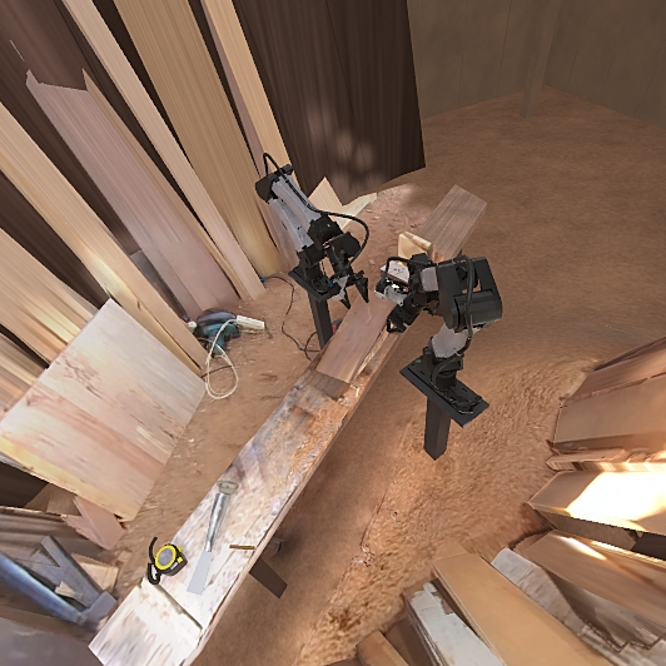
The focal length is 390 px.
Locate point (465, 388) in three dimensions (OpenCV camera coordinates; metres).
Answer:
(0.341, 0.143, 1.038)

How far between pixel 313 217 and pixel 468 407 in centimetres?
69.1

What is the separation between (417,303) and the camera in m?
1.06

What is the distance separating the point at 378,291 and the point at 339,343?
19.1 centimetres

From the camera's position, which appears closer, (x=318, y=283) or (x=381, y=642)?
(x=381, y=642)

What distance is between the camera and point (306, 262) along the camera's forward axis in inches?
52.07

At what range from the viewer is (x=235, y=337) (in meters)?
2.13

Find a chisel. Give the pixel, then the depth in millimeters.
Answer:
[204,558], 847 millimeters

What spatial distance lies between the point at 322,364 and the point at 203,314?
1.17 m

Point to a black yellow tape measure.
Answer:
(165, 557)

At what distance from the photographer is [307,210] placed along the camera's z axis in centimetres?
118.2

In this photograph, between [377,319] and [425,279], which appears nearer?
[425,279]

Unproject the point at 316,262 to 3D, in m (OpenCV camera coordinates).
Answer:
(-0.058, -0.242, 1.332)

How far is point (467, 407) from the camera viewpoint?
3.283ft

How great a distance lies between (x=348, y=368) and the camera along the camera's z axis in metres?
1.10

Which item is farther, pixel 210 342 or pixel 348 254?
pixel 210 342

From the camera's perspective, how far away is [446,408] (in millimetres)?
1017

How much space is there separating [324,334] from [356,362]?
0.52m

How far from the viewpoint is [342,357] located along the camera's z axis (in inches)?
44.53
